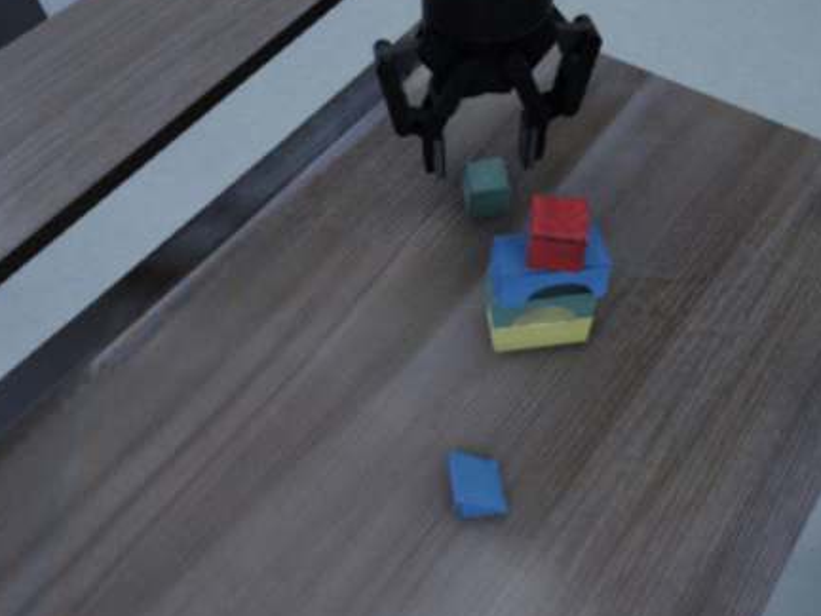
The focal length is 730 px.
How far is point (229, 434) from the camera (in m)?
0.457
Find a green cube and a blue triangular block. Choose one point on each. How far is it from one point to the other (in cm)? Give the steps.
Green cube: pixel (493, 189), depth ≈ 51.5 cm
Blue triangular block: pixel (477, 483), depth ≈ 40.7 cm
Offset in the image plane ≈ 17.5 cm
Depth offset = 51.5 - 40.7 = 10.8 cm
Total distance = √(offset in the image plane² + depth offset²) = √(17.5² + 10.8²) = 20.6 cm
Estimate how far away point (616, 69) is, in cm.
61.8
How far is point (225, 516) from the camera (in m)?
0.427
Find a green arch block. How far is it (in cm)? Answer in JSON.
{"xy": [559, 295], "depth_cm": 42.3}
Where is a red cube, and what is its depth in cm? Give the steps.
Pixel: (571, 225)
Opposite edges: (555, 269), (561, 198)
Size in the image = √((561 - 555)² + (269 - 198)²) = 71 px
True size ≈ 3.8 cm
Depth = focal length × true size / size in the image = 730 × 3.8 / 71 = 39.1 cm
